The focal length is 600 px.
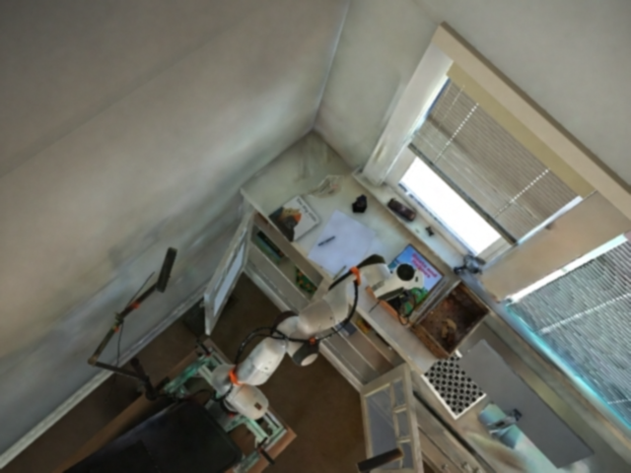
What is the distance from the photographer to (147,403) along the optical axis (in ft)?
8.607

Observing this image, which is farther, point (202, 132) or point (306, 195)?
point (306, 195)

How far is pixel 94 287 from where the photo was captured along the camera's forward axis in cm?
234.9

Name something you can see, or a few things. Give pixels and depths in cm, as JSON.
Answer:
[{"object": "plastic bag", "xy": [332, 180], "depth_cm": 278.4}, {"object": "white paper", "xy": [358, 243], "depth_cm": 275.4}, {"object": "book", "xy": [293, 220], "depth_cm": 273.0}, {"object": "woven basket", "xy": [457, 296], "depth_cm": 270.5}, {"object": "glass cabinet door", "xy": [225, 288], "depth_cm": 330.6}]

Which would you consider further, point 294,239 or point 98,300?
point 294,239

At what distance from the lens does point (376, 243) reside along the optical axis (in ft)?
9.089

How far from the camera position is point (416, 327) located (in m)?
2.562

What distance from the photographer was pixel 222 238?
319.1 cm

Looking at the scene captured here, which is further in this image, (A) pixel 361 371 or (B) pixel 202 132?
(A) pixel 361 371

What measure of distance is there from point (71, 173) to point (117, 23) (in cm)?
48.5

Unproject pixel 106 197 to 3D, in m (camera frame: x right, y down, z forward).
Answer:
(-0.646, -0.121, 1.872)

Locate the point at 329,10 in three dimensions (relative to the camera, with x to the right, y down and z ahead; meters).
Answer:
(0.049, -0.773, 2.063)

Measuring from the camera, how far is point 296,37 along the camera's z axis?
2.029 m

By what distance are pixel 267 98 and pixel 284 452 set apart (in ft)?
6.867

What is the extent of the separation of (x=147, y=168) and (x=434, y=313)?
141.9 cm

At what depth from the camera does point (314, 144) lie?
9.542ft

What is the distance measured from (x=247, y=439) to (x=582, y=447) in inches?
53.84

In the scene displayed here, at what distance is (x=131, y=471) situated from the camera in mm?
2308
